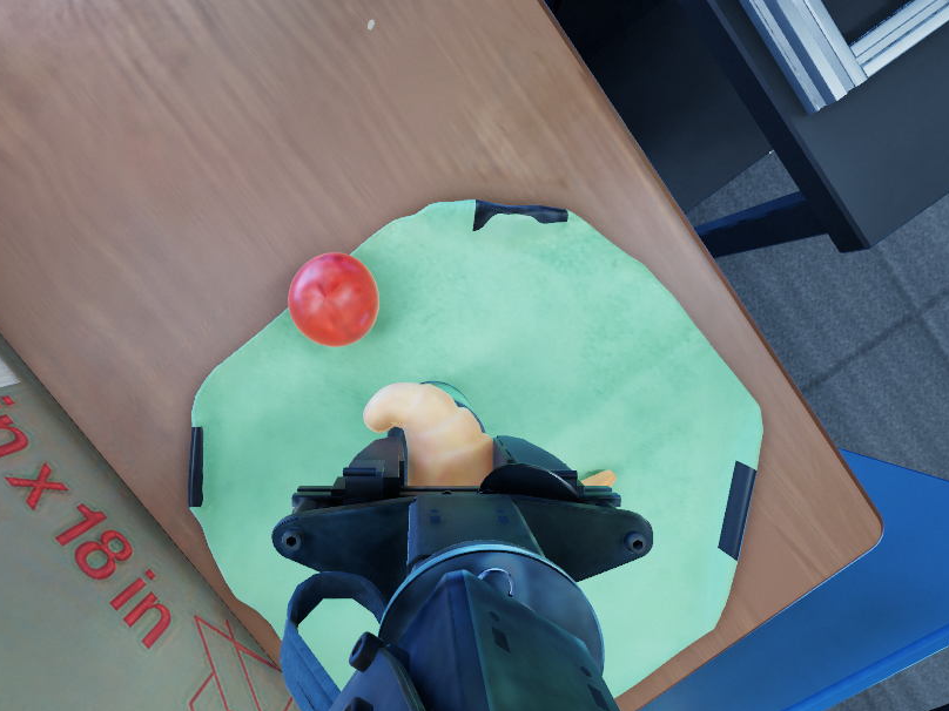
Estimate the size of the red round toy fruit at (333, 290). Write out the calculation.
Actual size ~ 4.5 cm
Edges: (333, 252), (333, 346)
Apparent size = 346 - 252 = 94 px
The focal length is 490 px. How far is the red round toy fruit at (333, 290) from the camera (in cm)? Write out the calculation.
Distance from the camera = focal length * actual size / apparent size = 490 * 4.5 / 94 = 23.5 cm
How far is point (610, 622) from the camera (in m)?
0.29
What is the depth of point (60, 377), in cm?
27.3
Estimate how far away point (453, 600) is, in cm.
7.2
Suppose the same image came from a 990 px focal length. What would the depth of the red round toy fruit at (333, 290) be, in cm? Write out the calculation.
Distance from the camera = focal length * actual size / apparent size = 990 * 4.5 / 94 = 47.4 cm
